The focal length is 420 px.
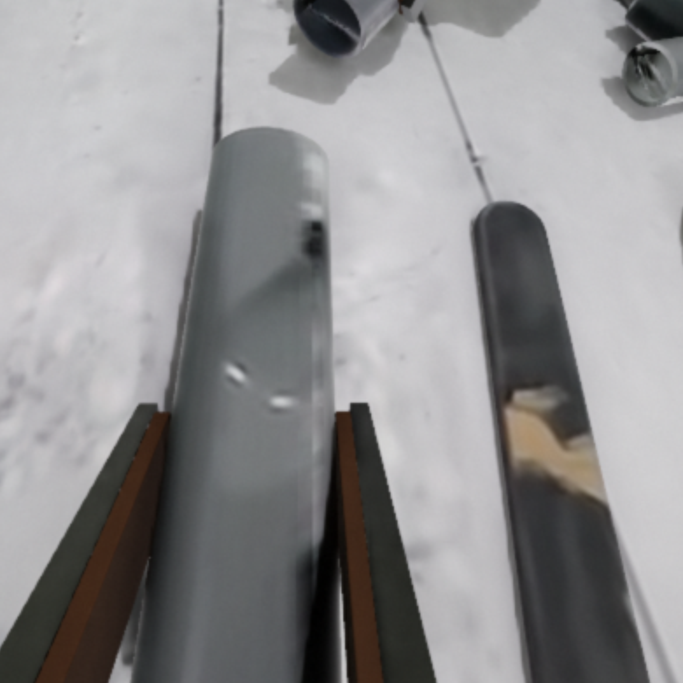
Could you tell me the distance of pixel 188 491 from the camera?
76 millimetres

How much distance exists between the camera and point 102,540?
2.72 inches

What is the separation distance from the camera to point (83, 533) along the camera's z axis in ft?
0.226

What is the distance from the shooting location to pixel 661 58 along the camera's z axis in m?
0.143

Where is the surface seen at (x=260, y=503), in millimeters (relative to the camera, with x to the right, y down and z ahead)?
(-14, 21, 74)

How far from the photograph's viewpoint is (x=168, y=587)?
2.91 inches

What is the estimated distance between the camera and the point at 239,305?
80mm

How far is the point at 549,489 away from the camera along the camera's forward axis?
0.113m

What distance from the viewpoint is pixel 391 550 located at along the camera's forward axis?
0.234 feet

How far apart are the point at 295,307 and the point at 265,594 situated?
43 millimetres

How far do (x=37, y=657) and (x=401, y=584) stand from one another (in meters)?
0.044

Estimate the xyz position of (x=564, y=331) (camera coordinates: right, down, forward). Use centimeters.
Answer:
(5.8, -0.8, 12.1)

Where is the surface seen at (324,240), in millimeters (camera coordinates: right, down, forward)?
(-5, -27, 94)

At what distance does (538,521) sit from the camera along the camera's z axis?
0.111 meters
